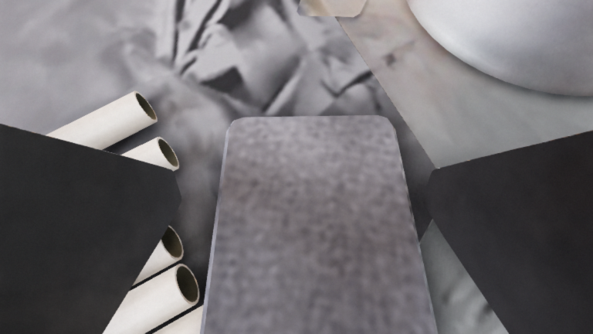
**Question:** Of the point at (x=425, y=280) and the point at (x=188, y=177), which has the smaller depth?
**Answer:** point at (x=425, y=280)

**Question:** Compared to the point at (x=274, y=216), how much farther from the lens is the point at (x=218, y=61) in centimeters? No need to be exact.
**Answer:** 4

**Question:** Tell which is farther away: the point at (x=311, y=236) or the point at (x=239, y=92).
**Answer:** point at (x=239, y=92)

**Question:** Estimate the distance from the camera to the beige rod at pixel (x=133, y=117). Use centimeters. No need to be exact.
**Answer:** 9

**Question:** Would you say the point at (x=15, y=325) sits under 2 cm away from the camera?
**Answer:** nope

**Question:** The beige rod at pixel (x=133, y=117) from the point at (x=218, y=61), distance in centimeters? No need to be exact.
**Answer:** 4

